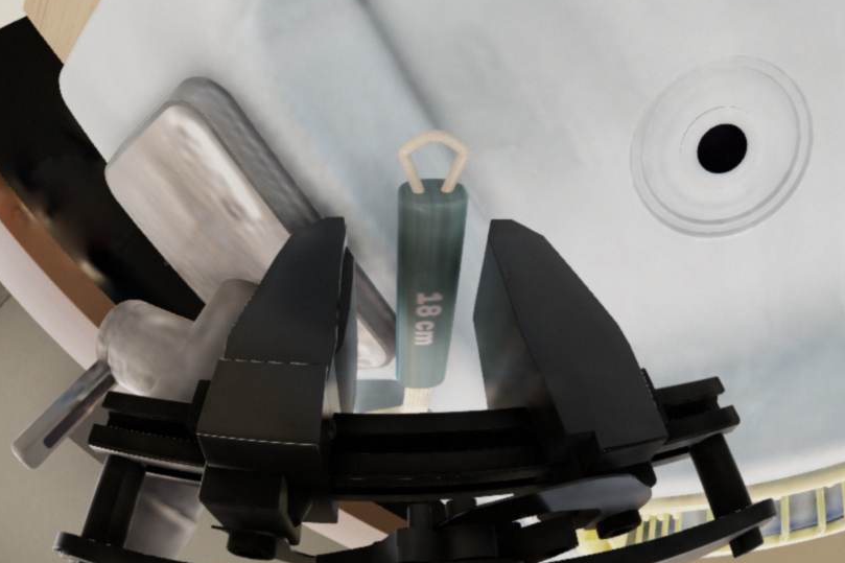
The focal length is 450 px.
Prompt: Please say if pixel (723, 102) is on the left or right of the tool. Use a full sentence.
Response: The lateral correction needed for pixel (723, 102) is to the right.

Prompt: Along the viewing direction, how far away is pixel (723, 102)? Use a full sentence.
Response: The depth of pixel (723, 102) is 103 mm.

